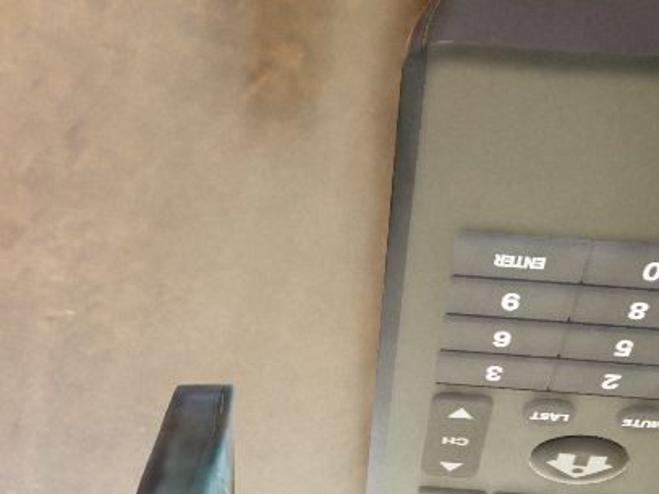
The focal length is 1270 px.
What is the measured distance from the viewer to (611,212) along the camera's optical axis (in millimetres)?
126

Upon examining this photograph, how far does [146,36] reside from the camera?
0.483 ft

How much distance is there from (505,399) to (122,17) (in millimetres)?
65

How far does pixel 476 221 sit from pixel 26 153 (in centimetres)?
6.5

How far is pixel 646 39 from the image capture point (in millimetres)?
112

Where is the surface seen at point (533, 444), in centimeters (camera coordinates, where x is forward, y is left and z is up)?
(16.6, -2.7, -2.6)

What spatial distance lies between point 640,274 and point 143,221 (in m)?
0.071

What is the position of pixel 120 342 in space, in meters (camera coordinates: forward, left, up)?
(0.195, 0.032, -0.015)

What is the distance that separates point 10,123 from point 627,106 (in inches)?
3.20

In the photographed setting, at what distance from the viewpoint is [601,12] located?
11.4cm

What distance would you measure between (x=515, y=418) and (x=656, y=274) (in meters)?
0.036

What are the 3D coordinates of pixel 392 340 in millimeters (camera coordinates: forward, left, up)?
(148, -7, -11)

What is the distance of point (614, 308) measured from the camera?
13.8 cm

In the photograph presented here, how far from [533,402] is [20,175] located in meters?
0.073

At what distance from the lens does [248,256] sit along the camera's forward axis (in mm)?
177

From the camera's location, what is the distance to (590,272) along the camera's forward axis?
0.133 metres

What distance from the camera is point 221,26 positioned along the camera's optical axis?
0.476 feet

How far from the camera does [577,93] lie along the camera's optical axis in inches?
4.45
